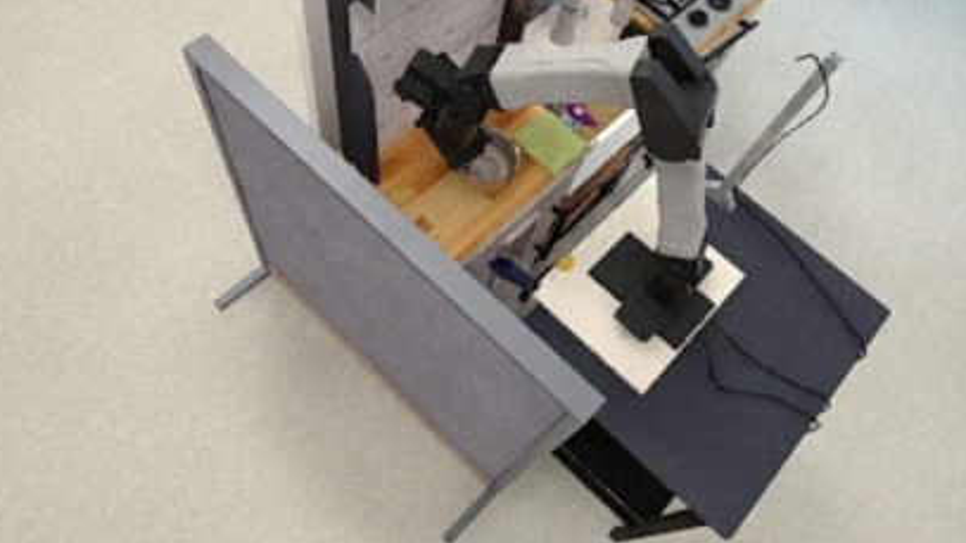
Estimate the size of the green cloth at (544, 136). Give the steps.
Actual size ≈ 9.9 cm
Edge pixels: (531, 123), (569, 161)
Size in pixels = sqrt((569 - 531)^2 + (161 - 123)^2) = 54 px
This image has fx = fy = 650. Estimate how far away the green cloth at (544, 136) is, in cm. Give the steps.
Depth = focal length * actual size / size in pixels = 650 * 9.9 / 54 = 119.2 cm
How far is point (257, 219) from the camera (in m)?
1.304
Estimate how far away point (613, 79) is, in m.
0.710
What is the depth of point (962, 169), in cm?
201.2
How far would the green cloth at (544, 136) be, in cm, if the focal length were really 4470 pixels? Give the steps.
Depth = focal length * actual size / size in pixels = 4470 * 9.9 / 54 = 819.5 cm
